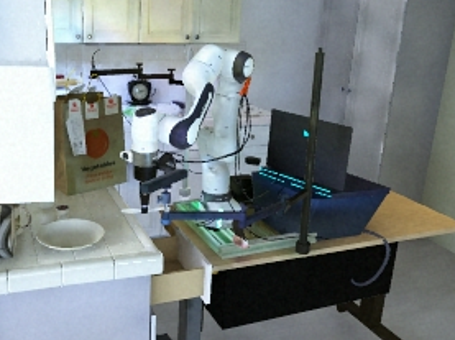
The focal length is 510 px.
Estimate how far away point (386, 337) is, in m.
2.574
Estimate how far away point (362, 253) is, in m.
2.256
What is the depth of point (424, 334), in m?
2.773
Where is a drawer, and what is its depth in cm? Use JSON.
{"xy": [184, 261], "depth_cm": 187.0}
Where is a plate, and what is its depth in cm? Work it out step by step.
Position in the image: (73, 238)
Opposite edges: (36, 234), (104, 234)
Apparent span = 104 - 36 = 68 px
True span ~ 21.9 cm
Distance from the camera = focal length * true span / apparent span = 510 * 21.9 / 68 = 164.2 cm
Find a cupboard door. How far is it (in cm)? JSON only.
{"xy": [99, 15], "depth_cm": 333.5}
